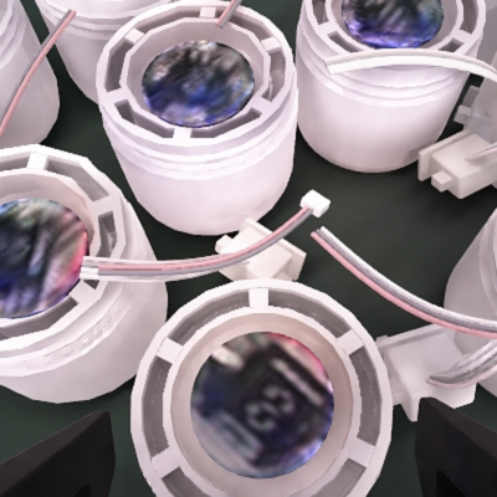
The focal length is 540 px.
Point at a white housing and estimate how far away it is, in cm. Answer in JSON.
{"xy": [188, 138], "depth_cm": 13.1}
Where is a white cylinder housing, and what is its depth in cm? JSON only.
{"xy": [295, 373], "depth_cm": 10.9}
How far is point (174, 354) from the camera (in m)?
0.109
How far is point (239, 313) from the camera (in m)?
0.113
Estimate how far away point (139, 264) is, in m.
0.118
